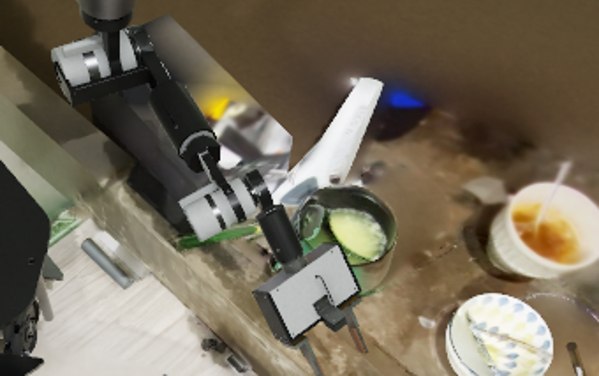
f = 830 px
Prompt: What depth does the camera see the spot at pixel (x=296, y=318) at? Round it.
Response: about 1.2m

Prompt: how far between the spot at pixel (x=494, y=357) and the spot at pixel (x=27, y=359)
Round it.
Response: about 0.8m

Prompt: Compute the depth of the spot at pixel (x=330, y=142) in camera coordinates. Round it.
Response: about 1.7m

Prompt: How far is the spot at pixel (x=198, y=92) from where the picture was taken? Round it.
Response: about 1.6m

